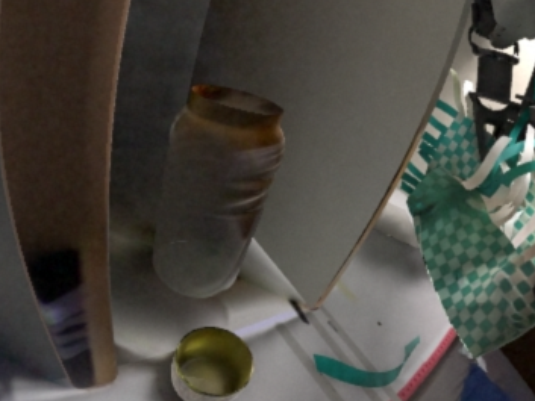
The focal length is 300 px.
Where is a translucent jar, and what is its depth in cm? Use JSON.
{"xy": [228, 147], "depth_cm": 17.6}
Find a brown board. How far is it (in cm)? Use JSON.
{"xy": [73, 59], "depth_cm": 5.9}
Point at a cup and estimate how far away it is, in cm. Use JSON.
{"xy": [211, 374], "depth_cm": 20.3}
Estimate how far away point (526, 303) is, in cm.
17.6
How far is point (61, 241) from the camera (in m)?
0.091
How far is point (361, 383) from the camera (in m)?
0.217
